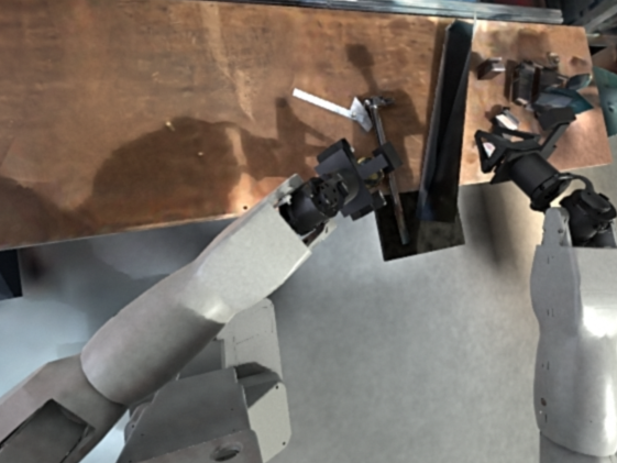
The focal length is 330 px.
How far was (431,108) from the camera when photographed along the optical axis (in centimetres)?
72.0

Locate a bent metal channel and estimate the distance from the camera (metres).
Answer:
[438, 183], 0.689 metres

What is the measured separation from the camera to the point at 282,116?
631 mm

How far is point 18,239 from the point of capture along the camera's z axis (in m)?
0.515

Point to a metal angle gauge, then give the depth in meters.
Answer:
[355,113], 0.653 meters

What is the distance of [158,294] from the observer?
15.96 inches

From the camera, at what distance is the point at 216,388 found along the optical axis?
69.7cm

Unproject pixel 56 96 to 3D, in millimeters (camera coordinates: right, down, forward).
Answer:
(-387, -211, 543)

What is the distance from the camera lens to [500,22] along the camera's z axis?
0.798 meters

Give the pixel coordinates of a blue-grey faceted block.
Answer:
(552,100)

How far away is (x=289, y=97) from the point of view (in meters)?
0.638

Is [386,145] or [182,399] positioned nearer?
[386,145]

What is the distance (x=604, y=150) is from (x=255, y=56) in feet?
3.107

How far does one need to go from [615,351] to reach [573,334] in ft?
0.191

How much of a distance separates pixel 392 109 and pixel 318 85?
0.166 meters

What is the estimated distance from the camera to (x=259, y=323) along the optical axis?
1261 millimetres

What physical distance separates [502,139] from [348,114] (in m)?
0.286

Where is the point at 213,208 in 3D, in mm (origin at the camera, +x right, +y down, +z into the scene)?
(-159, -41, 585)

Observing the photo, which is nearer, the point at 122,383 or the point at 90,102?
the point at 122,383

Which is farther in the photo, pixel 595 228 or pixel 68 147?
pixel 68 147
